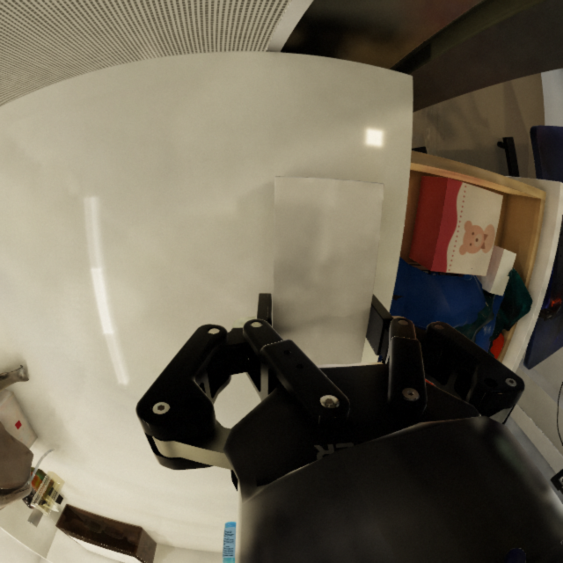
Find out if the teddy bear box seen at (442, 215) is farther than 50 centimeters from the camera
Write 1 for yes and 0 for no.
0

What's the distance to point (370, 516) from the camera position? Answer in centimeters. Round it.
Along the camera's viewing axis, point (370, 516) is 3 centimeters out.

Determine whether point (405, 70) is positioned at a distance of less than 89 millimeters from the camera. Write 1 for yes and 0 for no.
0

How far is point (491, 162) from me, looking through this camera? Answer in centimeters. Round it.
Point (491, 162) appears at a camera distance of 104 centimeters.

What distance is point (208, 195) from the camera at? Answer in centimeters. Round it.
Point (208, 195) is at a depth of 18 centimeters.

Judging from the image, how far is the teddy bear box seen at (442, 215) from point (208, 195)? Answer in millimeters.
The actual distance between the teddy bear box seen at (442, 215) and point (208, 195) is close to 299 millimeters.

